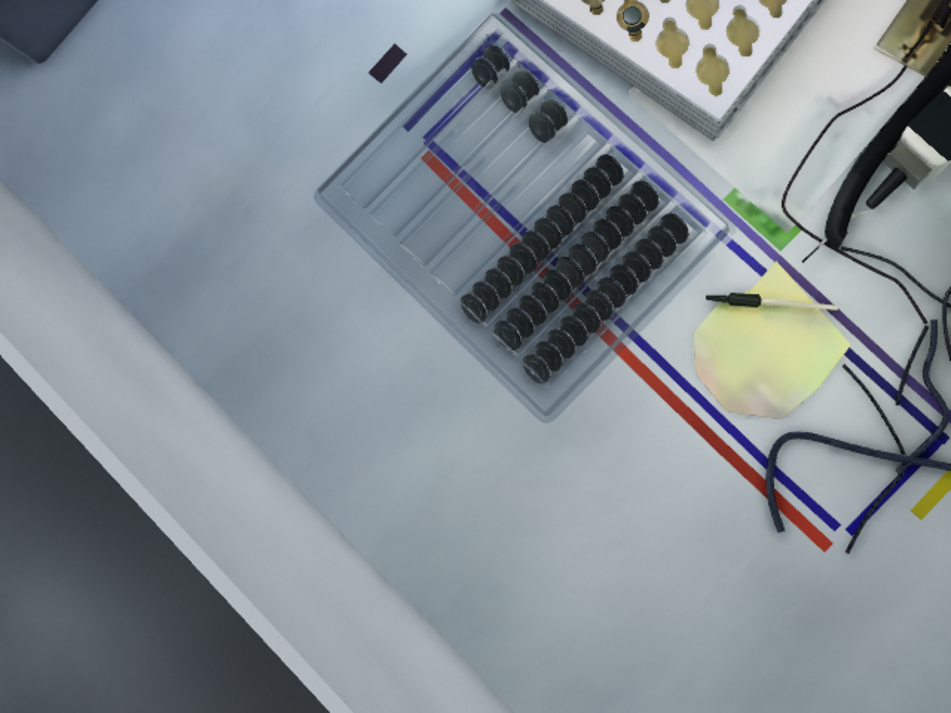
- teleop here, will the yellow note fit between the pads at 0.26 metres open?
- yes
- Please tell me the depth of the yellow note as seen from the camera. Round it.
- 1.2 metres
